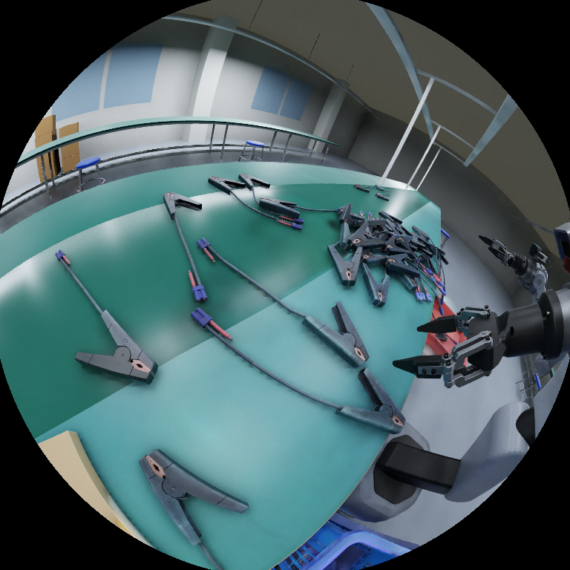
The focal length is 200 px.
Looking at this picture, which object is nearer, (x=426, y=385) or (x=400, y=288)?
(x=400, y=288)

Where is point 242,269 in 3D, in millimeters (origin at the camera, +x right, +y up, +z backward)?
(-79, 30, -369)

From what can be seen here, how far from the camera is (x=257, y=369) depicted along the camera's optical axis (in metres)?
0.254

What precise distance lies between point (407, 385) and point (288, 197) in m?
0.646

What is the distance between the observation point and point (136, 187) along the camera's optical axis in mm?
465

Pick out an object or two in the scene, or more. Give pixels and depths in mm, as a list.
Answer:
- cable clamp [177, 479]: 117 mm

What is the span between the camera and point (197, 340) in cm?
25.5

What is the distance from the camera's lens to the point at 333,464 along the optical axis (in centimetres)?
18.5

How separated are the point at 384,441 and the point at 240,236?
47.7cm

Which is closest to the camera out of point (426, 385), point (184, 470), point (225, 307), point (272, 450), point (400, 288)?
point (184, 470)

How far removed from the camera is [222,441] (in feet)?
0.581

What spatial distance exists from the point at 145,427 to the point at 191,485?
0.085 m

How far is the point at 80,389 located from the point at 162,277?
8.90 inches

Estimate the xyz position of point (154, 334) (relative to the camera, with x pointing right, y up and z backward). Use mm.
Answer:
(-182, -69, -236)

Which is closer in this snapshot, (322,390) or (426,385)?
(322,390)

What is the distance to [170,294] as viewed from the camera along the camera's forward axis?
0.286 metres

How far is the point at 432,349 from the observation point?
2.332ft

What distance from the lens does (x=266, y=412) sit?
21.8 centimetres
